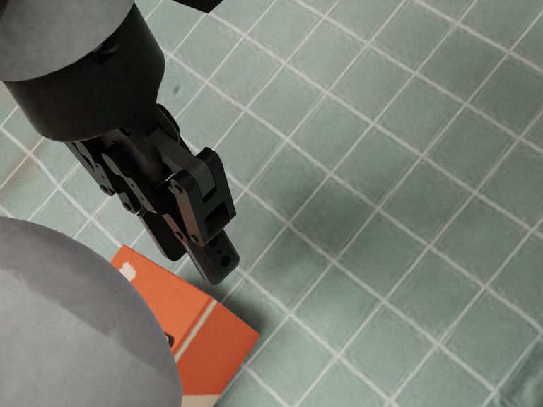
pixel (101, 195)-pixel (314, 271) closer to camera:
Pixel (314, 271).
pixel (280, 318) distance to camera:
90 centimetres.
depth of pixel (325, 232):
91 centimetres.
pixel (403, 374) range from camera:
83 centimetres.
